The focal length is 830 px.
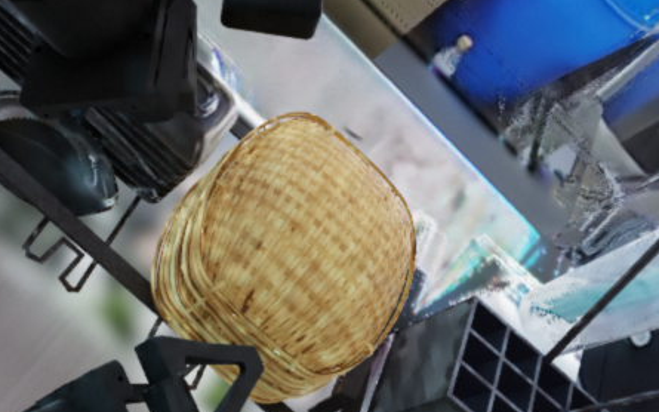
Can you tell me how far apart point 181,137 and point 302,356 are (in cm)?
16.3

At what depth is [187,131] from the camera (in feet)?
1.774

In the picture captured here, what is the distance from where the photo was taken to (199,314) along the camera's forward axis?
19.76 inches

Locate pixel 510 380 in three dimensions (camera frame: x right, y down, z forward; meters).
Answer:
(0.135, 0.130, 0.644)

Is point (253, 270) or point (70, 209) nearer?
point (253, 270)

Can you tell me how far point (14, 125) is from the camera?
54.2 centimetres

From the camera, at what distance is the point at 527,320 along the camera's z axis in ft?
2.634

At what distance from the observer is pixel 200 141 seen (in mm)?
544

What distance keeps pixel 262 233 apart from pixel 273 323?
54mm

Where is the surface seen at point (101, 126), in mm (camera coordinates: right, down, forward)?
(-157, -54, 559)

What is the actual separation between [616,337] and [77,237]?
0.488 m

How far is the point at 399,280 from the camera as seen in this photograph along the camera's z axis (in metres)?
0.555

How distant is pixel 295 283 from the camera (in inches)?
19.64

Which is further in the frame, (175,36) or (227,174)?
(227,174)

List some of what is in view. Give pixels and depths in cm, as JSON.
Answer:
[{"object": "black wire rack", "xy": [8, 165], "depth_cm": 50.2}, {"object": "tan wicker basket", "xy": [242, 303], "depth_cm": 49.2}]

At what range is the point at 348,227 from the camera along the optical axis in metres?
0.526

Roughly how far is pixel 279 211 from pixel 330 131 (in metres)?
0.120
